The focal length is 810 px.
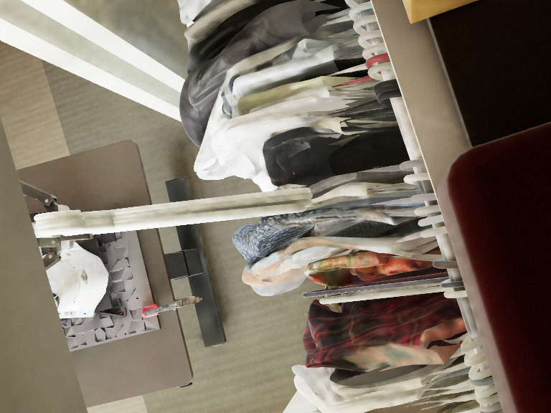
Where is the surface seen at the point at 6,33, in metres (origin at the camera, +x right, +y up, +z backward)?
(-0.312, 0.201, -0.942)

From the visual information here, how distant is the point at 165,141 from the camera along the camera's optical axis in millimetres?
2742

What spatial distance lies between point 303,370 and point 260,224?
0.290m

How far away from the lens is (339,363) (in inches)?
42.55

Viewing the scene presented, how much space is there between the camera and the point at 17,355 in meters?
0.545

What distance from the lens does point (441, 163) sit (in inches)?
33.92

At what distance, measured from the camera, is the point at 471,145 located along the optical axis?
2.713 feet

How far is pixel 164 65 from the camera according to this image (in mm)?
1350

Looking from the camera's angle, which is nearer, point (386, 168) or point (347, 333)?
point (386, 168)

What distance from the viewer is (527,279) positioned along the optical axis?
618 millimetres

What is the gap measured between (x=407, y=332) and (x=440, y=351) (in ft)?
0.184

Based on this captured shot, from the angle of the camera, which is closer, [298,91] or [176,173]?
[298,91]

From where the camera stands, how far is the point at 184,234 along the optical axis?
2646mm

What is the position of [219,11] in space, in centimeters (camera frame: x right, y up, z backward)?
(-7.8, 27.2, -113.3)

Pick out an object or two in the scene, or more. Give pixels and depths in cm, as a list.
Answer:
- long off-white bar (57, 222): 86.1 cm

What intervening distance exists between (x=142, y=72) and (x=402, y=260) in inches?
24.00

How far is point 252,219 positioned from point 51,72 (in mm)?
870

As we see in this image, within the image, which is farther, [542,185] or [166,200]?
[166,200]
